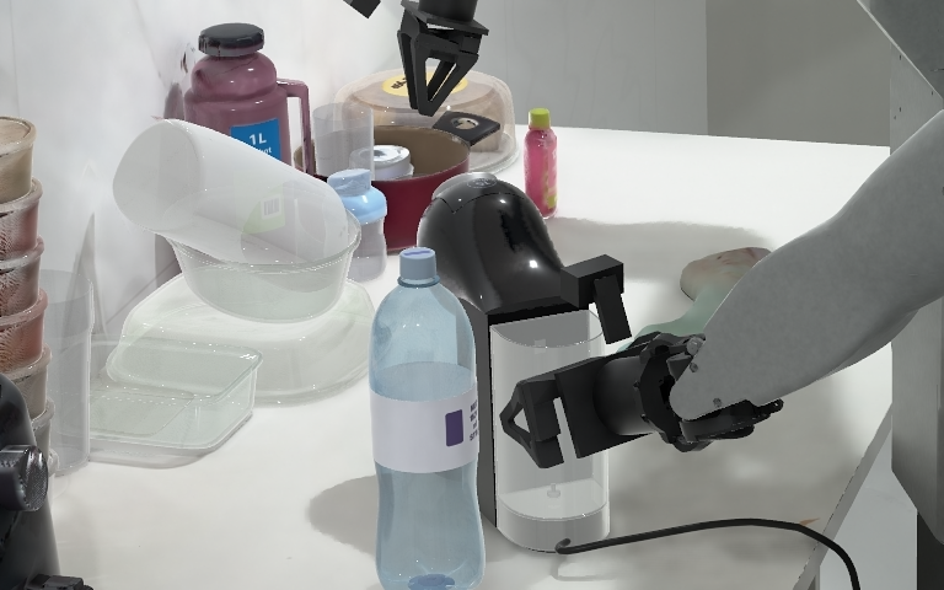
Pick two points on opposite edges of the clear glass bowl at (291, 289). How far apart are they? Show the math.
Physical size ~ 15.9 cm
Edges: (189, 287), (351, 260)
Size in pixels = sqrt((351 - 189)**2 + (287 - 260)**2) = 164 px
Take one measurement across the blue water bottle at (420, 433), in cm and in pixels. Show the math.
Physical size ~ 8.4 cm
Edges: (371, 435), (477, 431)
Size in pixels = sqrt((477 - 371)**2 + (435 - 431)**2) = 106 px
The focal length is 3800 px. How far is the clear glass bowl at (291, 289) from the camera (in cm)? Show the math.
Distance = focal length * physical size / size in pixels = 3800 * 15.9 / 164 = 368.4 cm
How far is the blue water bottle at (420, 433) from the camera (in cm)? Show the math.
Distance = focal length * physical size / size in pixels = 3800 * 8.4 / 106 = 301.1 cm
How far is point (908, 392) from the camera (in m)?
3.208
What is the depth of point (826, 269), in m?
2.592
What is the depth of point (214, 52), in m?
3.607
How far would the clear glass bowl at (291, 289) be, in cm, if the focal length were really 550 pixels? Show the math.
Distance = focal length * physical size / size in pixels = 550 * 15.9 / 164 = 53.3 cm
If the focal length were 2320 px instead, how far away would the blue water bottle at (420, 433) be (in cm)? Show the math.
Distance = focal length * physical size / size in pixels = 2320 * 8.4 / 106 = 183.8 cm
